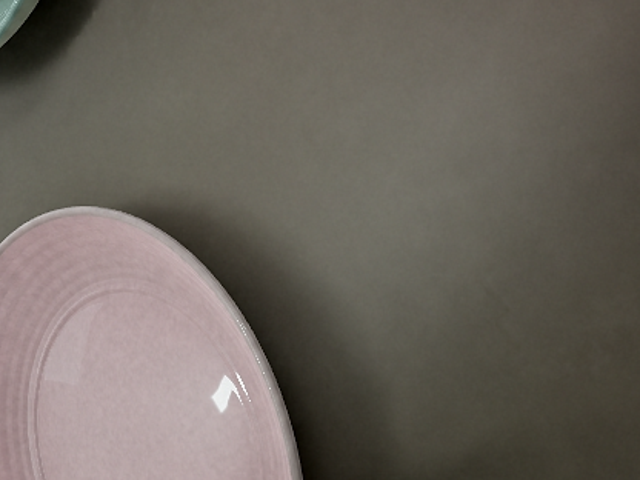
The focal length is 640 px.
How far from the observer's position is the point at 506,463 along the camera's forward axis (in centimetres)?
18.6

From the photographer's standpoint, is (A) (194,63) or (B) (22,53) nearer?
(A) (194,63)

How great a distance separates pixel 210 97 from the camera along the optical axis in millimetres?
239

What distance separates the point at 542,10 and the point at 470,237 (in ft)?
0.211

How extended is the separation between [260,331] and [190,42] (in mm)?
113

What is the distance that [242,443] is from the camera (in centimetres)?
23.0

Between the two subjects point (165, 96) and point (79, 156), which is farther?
point (79, 156)

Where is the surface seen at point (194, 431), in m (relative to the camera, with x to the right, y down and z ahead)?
(-0.048, 0.073, 0.240)

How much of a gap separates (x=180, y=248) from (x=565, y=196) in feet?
0.383

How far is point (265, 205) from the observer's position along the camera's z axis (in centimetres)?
22.7

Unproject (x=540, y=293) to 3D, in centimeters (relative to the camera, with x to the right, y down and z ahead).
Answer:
(6.0, 1.5, 18.0)

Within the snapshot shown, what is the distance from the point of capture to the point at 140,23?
10.12 inches

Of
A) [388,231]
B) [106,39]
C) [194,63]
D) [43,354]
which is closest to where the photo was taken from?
[388,231]

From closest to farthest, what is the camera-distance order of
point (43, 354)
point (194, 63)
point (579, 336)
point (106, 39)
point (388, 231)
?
point (579, 336)
point (388, 231)
point (194, 63)
point (106, 39)
point (43, 354)

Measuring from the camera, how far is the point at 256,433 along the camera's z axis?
0.226 m

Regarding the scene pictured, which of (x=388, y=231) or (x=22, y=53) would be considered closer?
(x=388, y=231)

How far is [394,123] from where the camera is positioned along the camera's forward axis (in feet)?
0.661

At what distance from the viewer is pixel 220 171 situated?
0.779ft

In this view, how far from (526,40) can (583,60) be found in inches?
0.64

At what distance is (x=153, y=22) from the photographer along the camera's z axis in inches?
9.98

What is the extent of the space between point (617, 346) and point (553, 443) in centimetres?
3.2

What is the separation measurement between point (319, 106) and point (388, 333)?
3.05 inches

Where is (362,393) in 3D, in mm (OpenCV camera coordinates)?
(14, 50, 209)
